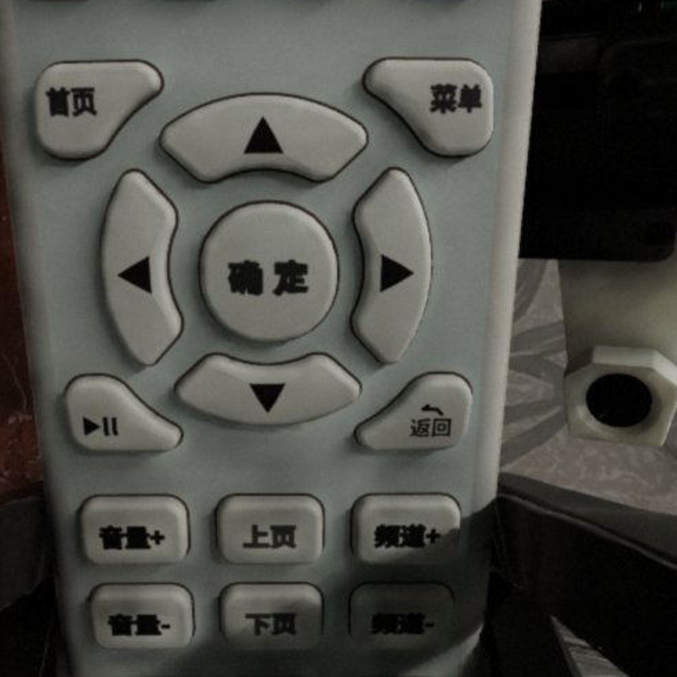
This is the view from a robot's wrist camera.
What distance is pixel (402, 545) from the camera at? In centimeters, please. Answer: ~7.4 centimeters
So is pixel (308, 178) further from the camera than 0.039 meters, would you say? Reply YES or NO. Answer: YES
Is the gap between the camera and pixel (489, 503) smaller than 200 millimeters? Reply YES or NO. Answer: YES
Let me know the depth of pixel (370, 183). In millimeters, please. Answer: ~66 millimeters
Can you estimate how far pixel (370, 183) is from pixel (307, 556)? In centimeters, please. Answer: ~3.8 centimeters
